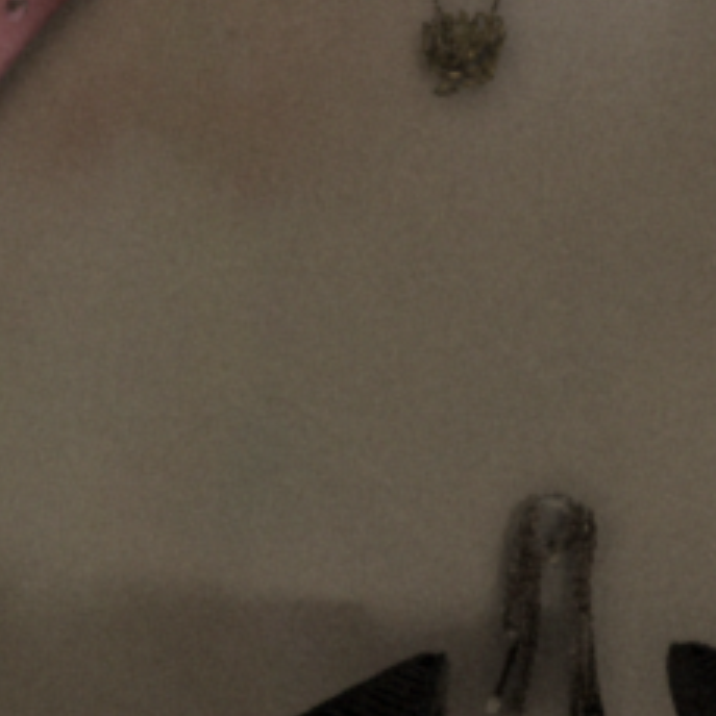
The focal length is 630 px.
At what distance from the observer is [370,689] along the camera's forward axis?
0.107 metres

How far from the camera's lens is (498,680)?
13.6 cm

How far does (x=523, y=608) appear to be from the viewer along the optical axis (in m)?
0.142

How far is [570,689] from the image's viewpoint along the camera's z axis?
13.6 centimetres

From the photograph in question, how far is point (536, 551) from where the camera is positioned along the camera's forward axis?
0.140m

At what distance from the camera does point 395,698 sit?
103 mm

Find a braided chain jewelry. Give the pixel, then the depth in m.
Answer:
[583, 617], 0.134 m

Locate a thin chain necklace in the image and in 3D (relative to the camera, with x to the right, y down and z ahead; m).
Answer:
(448, 42), at (0.023, -0.088, 0.160)
